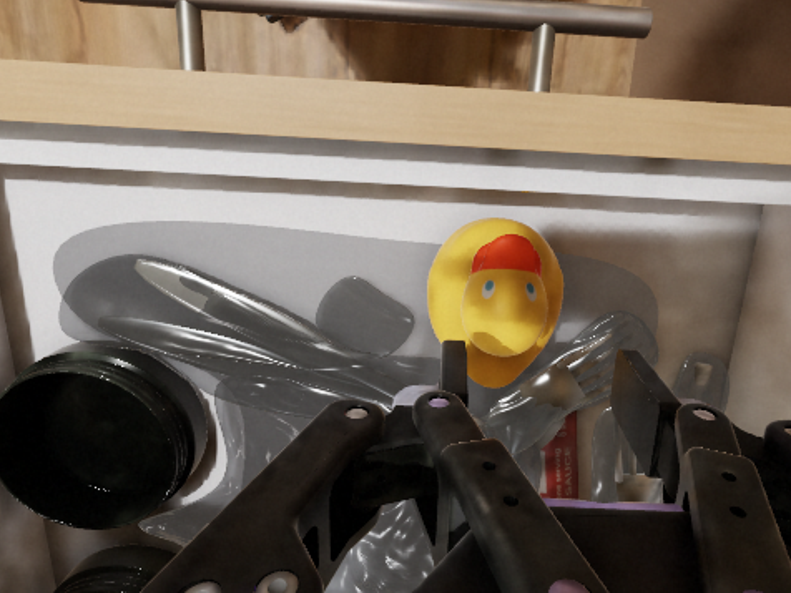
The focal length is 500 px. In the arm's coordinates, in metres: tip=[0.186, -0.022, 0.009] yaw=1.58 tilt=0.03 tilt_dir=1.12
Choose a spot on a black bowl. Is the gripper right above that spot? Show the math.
Black bowl: pixel (75, 455)
Where the gripper would land: (525, 339)
Offset right in the picture ≈ -0.226 m
Offset up in the picture ≈ -0.107 m
Picture right, in the arm's axes = (cos(yaw), sin(yaw)) = (cos(1.58), sin(1.58)) = (-0.009, 1.000)
Picture up, in the arm's axes = (-sin(yaw), cos(yaw)) = (-1.000, -0.009)
Move = offset right * picture right + offset up * picture up = -0.226 * (-0.009, 1.000) + (-0.107) * (-1.000, -0.009) = (0.109, -0.225) m
Target = tip + move = (0.186, -0.022) + (0.109, -0.225) = (0.295, -0.247) m
Length of the move = sqrt(0.109^2 + (-0.225)^2) = 0.250 m
Lined up (within 0.02 m)? 0.250 >= 0.02, so no
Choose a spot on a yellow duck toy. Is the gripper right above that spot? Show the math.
Yellow duck toy: pixel (481, 293)
Where the gripper would land: (525, 339)
Offset right in the picture ≈ -0.018 m
Offset up in the picture ≈ 0.016 m
Picture right, in the arm's axes = (cos(yaw), sin(yaw)) = (cos(1.58), sin(1.58)) = (-0.009, 1.000)
Picture up, in the arm's axes = (-sin(yaw), cos(yaw)) = (-1.000, -0.009)
Move = offset right * picture right + offset up * picture up = -0.018 * (-0.009, 1.000) + 0.016 * (-1.000, -0.009) = (-0.016, -0.018) m
Target = tip + move = (0.186, -0.022) + (-0.016, -0.018) = (0.170, -0.040) m
Length of the move = sqrt((-0.016)^2 + (-0.018)^2) = 0.024 m
Lined up (within 0.02 m)? 0.024 >= 0.02, so no
